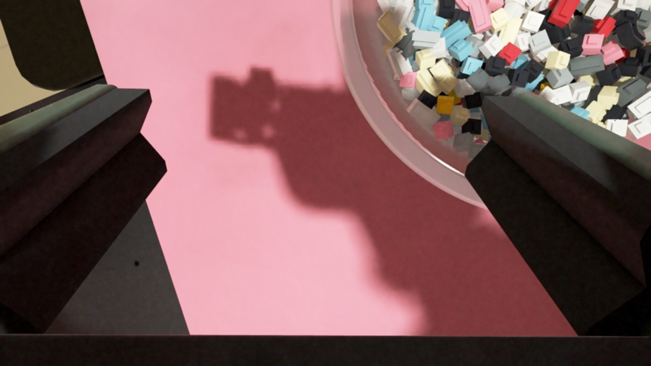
The loose tiny toy brick near (568, 10) and point (30, 241) are 18 centimetres apart.
The distance from the camera to the loose tiny toy brick near (568, 10) is 15 centimetres.
The camera's distance to point (483, 94) comes out to 16 centimetres.
In camera coordinates, point (555, 72) has a depth of 15 centimetres.
Between point (30, 241) and point (440, 30), the one lying at greater depth is point (440, 30).
